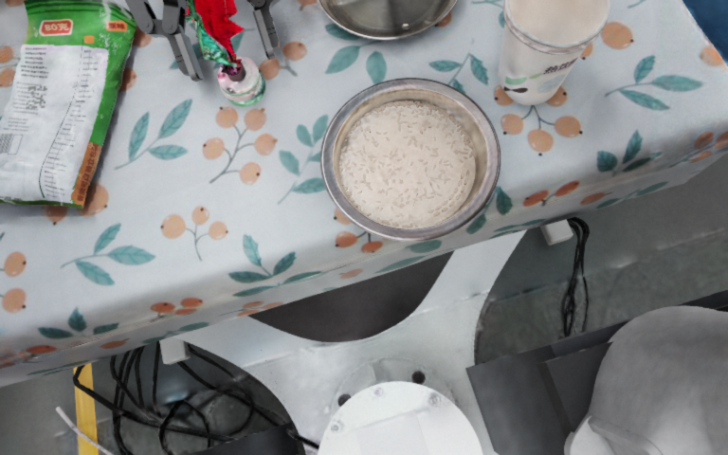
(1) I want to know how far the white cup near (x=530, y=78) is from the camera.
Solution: Approx. 38.7 centimetres.
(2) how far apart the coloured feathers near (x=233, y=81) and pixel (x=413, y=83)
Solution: Approx. 15.7 centimetres.
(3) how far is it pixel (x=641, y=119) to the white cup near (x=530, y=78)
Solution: Approx. 10.7 centimetres.
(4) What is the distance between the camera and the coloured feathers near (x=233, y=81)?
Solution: Approx. 43.1 centimetres.
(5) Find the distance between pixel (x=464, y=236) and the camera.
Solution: Approx. 47.9 centimetres.
